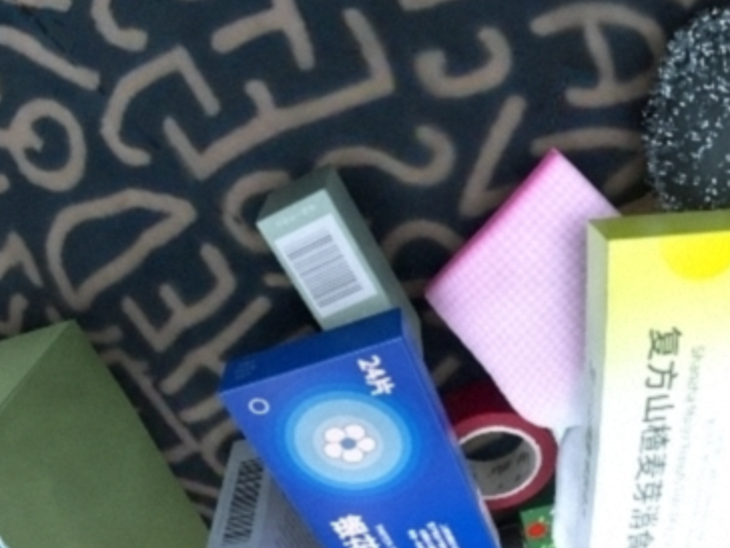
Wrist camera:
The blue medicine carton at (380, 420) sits 18.4 centimetres from the camera.
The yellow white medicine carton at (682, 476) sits 16.6 centimetres from the camera.
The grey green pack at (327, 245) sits 17.7 centimetres from the camera.
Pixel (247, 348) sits 22.1 centimetres from the camera.
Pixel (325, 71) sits 17.9 centimetres from the camera.
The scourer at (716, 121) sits 15.3 centimetres from the camera.
